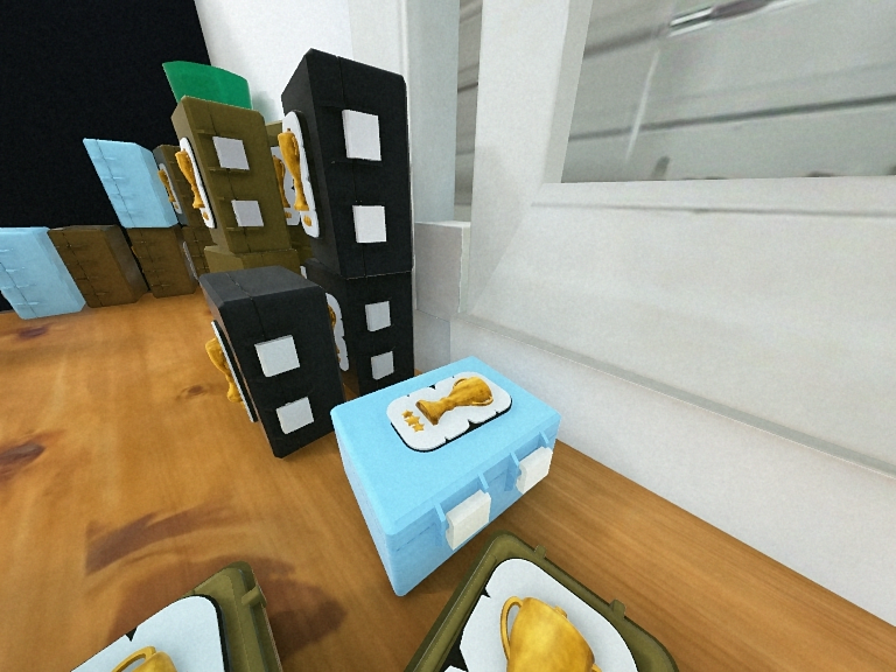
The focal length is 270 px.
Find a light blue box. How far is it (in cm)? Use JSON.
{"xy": [428, 464], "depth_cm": 13.2}
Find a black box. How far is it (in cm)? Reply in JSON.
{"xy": [281, 341], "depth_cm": 16.5}
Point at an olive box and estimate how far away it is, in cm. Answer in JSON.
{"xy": [231, 182], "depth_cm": 24.6}
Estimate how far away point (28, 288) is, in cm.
39.6
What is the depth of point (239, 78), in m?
0.40
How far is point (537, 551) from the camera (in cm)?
11.5
